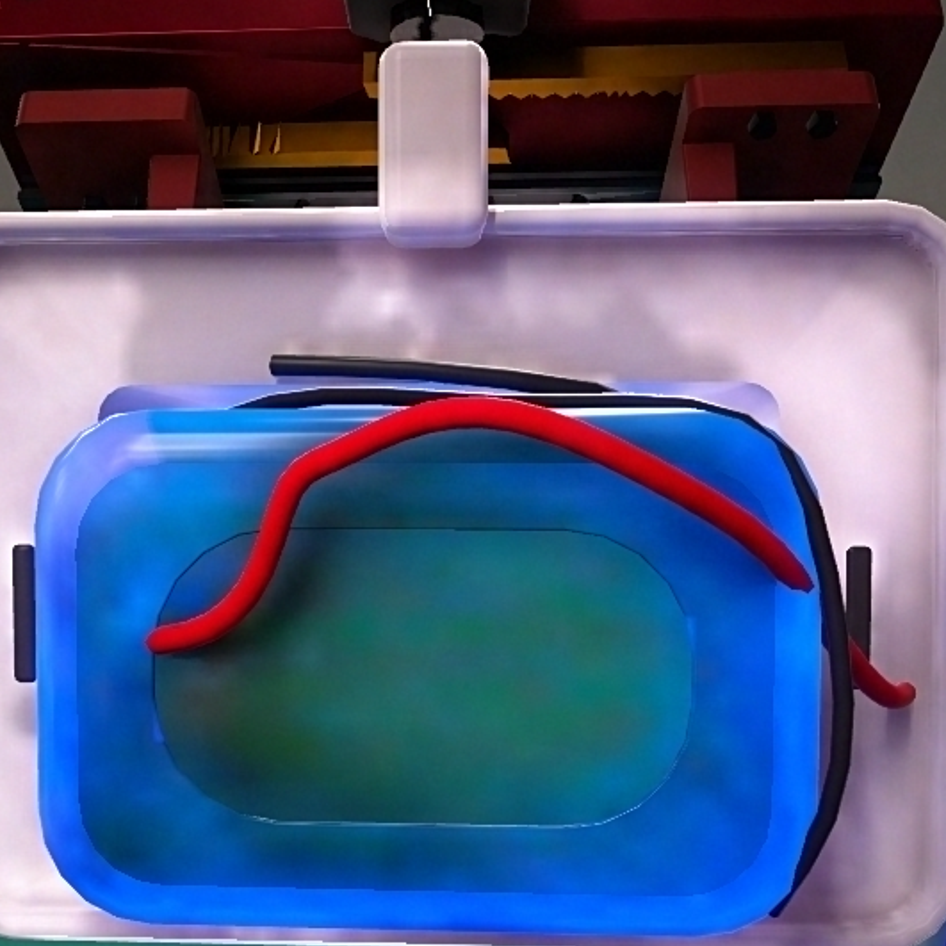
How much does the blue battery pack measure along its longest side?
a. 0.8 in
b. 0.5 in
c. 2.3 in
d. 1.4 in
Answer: c
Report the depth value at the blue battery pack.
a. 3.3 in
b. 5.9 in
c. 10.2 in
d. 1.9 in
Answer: a
